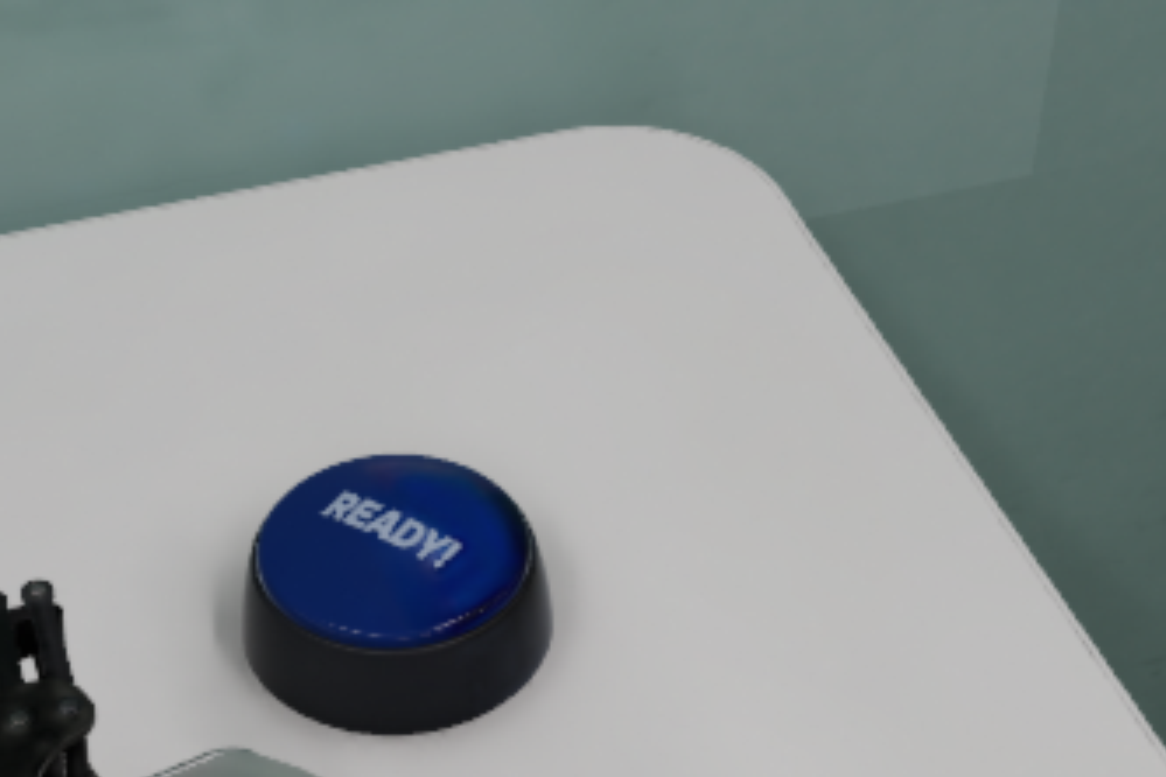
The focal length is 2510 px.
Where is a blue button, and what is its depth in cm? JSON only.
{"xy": [369, 547], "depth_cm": 68.0}
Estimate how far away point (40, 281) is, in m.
0.829
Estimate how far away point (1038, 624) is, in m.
0.710
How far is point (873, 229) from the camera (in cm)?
96.7
